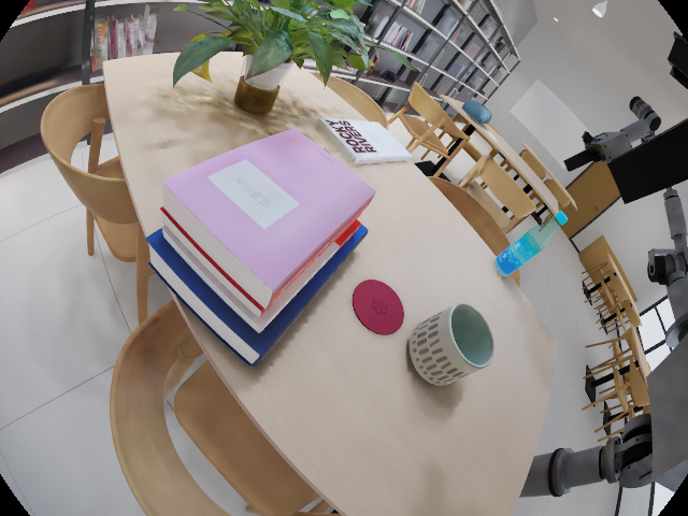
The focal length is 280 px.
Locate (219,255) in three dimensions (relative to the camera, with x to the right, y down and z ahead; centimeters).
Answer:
(-10.5, -0.2, 22.1)

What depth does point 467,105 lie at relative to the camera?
196.8 cm

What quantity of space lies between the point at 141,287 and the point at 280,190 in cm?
57.5

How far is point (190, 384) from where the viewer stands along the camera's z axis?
18.70 inches

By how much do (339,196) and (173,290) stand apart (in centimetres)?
22.0

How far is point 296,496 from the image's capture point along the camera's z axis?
0.43 meters

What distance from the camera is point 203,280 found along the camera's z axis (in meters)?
0.25

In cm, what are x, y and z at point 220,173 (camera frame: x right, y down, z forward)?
(-12.0, -8.2, 24.7)

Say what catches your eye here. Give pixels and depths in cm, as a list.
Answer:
- blue book (228, 334): 26.2 cm
- potted plant (269, 44): 34.7 cm
- dark red round coaster (374, 310): 39.5 cm
- white book (355, 146): 61.1 cm

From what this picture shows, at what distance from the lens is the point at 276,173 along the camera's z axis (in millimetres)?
284

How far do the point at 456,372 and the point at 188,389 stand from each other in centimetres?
49.9

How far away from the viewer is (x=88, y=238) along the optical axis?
0.76 meters

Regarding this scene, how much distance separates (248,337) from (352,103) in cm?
104.1

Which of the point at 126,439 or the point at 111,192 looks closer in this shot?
the point at 126,439

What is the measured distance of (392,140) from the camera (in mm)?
741

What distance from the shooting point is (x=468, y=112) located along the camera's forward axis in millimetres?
1985

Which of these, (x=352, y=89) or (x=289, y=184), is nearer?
(x=289, y=184)

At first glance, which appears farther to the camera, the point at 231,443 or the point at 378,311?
the point at 231,443
